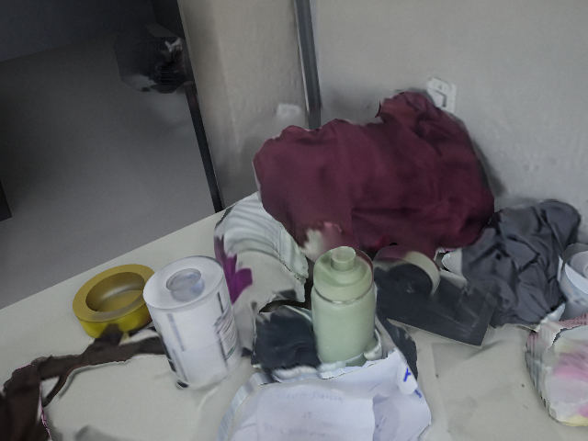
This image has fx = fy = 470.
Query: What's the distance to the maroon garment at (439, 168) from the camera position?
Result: 777 mm
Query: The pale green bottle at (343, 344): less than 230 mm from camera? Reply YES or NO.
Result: NO
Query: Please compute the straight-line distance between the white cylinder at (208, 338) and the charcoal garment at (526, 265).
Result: 459 mm
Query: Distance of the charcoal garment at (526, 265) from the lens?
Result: 679 mm
